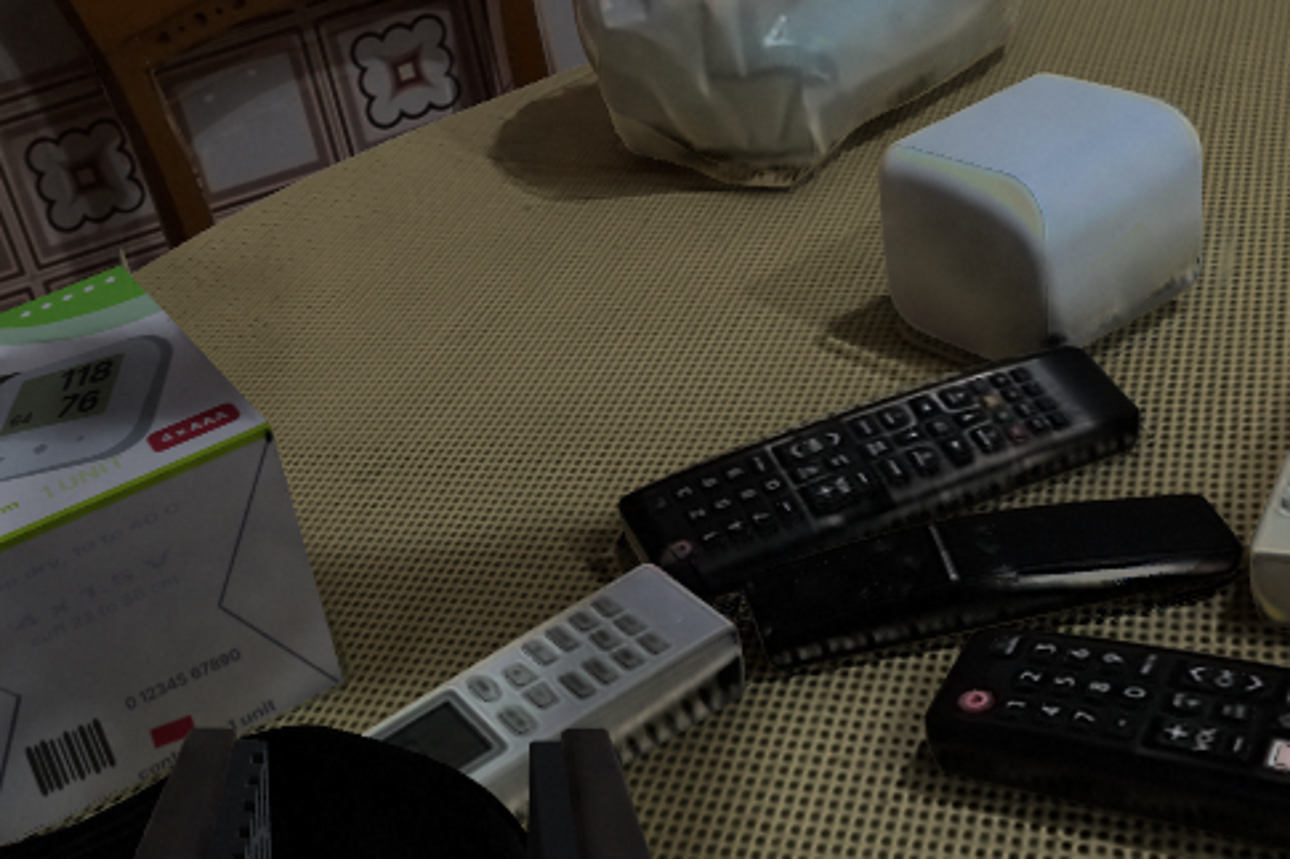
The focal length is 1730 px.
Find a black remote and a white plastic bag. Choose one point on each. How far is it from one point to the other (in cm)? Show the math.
Black remote: pixel (1118, 759), depth: about 41.5 cm
White plastic bag: pixel (836, 19), depth: about 77.2 cm
Offset in the image plane: about 26.7 cm
Depth offset = 77.2 - 41.5 = 35.7 cm
Total distance = sqrt(offset in the image plane^2 + depth offset^2) = sqrt(26.7^2 + 35.7^2) = 44.6 cm
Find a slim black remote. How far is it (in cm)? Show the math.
Location: (958, 573)
Edge pixels: (753, 619), (1222, 518)
Apparent size = sqrt((1222 - 753)^2 + (619 - 518)^2) = 480 px
Actual size: about 13.7 cm
Distance from the camera = focal length * actual size / apparent size = 1730 * 13.7 / 480 = 49.4 cm
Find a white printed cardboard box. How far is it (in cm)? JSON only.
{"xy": [22, 525], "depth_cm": 49.0}
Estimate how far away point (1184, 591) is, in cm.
49.6
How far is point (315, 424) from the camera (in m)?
0.708
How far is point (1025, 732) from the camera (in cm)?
42.8
